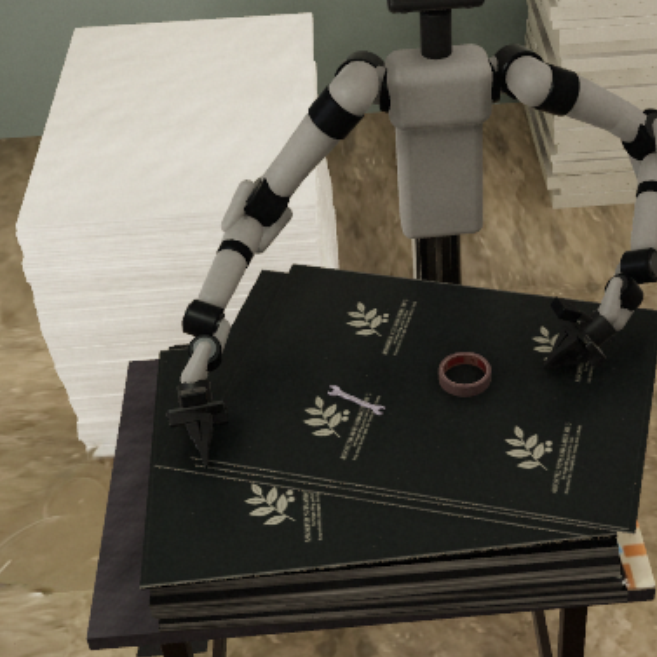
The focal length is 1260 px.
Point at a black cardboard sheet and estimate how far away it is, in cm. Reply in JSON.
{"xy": [318, 342], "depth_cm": 238.7}
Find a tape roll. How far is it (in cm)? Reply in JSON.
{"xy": [474, 358], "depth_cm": 231.0}
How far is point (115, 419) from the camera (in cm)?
329.8
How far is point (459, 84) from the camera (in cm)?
235.1
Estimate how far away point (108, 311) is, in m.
3.106
